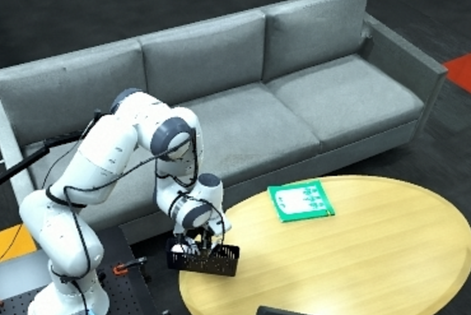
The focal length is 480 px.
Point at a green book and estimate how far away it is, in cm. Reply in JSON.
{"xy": [309, 205], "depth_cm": 195.1}
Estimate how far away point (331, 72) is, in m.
2.824
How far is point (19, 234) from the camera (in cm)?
255.8
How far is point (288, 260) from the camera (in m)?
1.784
